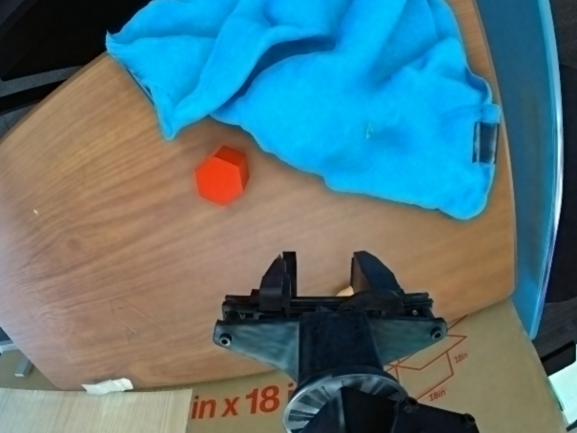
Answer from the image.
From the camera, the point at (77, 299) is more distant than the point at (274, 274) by 15.7 centimeters.
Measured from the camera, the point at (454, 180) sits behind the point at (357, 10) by 6.2 centimeters.
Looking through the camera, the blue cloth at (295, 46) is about 19.4 centimeters away.
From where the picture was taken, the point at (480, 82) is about 18.5 centimeters away.
